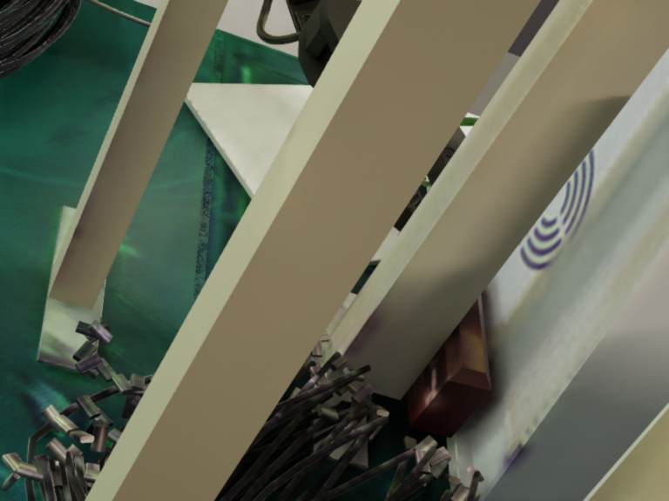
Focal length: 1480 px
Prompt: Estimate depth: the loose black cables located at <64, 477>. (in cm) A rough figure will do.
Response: Depth: 76 centimetres.

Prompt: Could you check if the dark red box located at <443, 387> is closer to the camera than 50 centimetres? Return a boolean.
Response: false

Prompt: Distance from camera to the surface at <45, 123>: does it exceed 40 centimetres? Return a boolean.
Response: true

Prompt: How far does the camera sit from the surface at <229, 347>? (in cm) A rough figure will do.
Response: Its depth is about 45 centimetres.

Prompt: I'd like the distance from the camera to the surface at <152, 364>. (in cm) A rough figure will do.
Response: I'd estimate 90 centimetres.

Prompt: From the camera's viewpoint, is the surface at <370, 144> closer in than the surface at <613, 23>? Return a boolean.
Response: true

